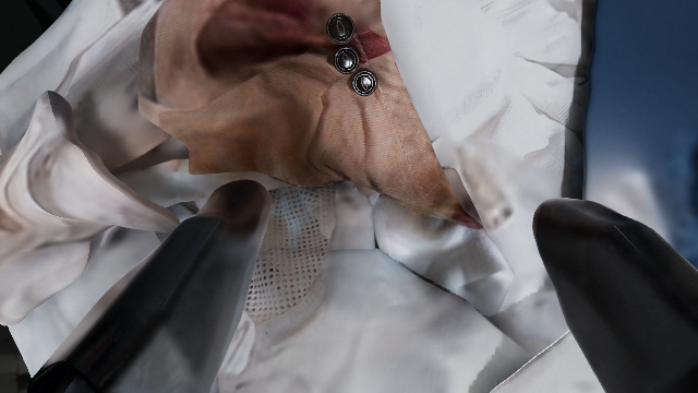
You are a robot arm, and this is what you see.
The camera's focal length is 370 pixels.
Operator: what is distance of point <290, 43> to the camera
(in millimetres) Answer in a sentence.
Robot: Point <290, 43> sits about 144 mm away.
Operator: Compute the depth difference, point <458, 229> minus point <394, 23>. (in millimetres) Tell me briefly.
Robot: Approximately -33 mm.
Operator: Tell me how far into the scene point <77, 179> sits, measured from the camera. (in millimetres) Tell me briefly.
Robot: Depth: 126 mm.
